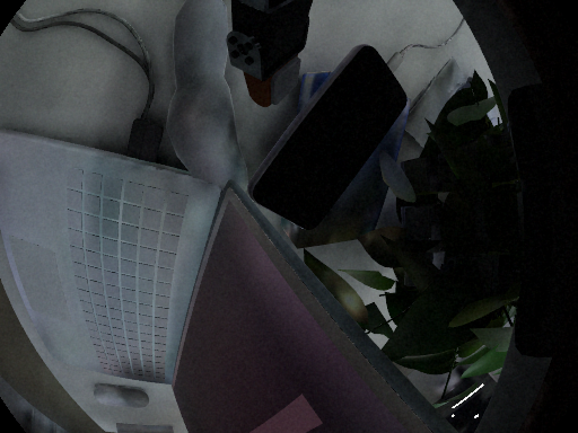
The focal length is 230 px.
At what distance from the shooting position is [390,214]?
26.4 centimetres

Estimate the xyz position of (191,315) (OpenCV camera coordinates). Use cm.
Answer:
(-10.0, 10.1, 21.1)

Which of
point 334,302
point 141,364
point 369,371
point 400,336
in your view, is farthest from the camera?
point 141,364

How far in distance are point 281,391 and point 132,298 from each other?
0.604ft

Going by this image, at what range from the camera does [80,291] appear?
6.67 inches

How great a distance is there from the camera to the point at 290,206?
17.9 centimetres

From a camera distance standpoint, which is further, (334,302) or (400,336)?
(400,336)

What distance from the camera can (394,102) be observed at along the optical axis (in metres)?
0.17

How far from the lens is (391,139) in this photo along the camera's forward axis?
207mm

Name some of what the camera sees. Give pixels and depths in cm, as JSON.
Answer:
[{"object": "green potted plant", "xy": [438, 325], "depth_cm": 11.1}, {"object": "black cable adapter", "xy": [149, 142], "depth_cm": 14.9}, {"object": "black rectangular slab", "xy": [371, 100], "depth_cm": 16.1}]

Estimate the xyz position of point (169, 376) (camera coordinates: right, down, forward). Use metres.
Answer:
(-0.190, 0.255, 0.280)

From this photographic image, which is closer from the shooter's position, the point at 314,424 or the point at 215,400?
the point at 314,424

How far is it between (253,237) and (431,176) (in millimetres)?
142

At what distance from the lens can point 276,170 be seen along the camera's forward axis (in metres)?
0.16

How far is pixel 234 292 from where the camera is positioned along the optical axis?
145mm

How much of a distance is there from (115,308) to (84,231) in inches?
3.89

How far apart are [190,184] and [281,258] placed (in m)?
0.10

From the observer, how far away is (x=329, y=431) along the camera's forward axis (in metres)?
0.07
